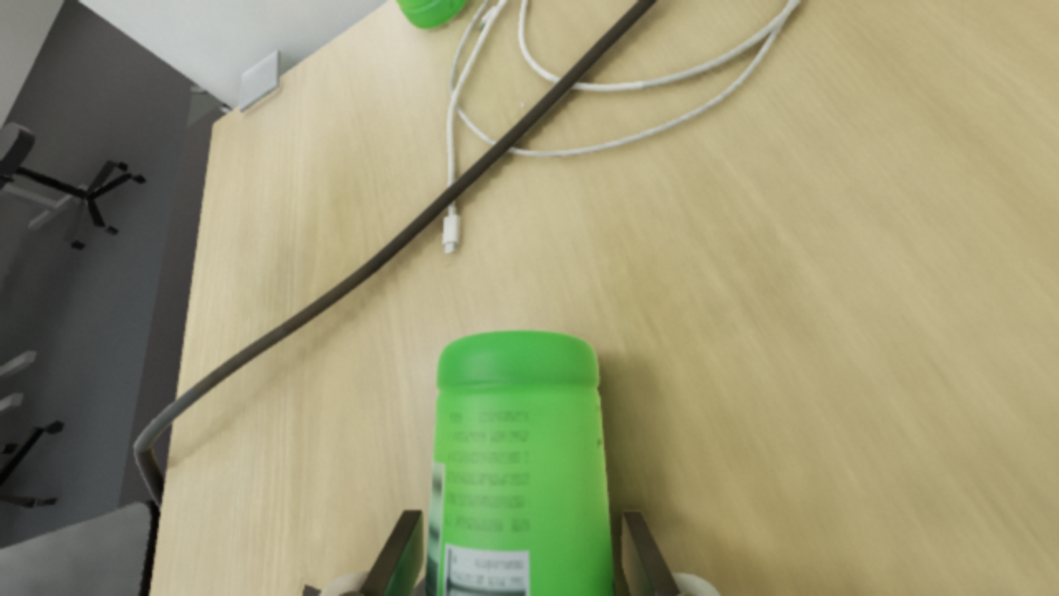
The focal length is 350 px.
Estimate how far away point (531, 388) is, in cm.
11.4
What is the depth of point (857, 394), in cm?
13.3
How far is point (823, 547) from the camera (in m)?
0.12
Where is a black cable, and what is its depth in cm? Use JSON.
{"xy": [240, 358], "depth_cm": 21.8}
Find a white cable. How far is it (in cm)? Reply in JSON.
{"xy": [737, 52], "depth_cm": 18.9}
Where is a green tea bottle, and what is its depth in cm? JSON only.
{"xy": [503, 527], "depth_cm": 10.1}
